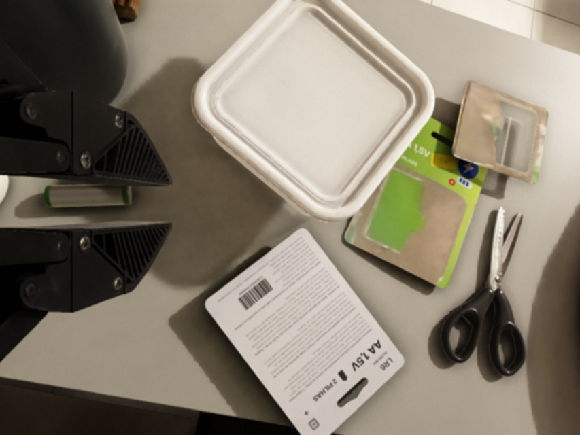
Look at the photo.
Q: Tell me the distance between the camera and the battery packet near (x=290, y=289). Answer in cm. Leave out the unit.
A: 27.2
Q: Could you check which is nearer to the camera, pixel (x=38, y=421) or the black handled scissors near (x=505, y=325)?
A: black handled scissors near (x=505, y=325)
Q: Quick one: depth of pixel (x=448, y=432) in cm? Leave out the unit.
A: 29.1
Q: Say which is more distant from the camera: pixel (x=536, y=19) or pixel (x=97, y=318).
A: pixel (x=536, y=19)
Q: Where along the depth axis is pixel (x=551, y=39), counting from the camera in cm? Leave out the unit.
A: 166.4
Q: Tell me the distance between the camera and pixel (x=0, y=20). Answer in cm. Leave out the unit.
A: 17.2
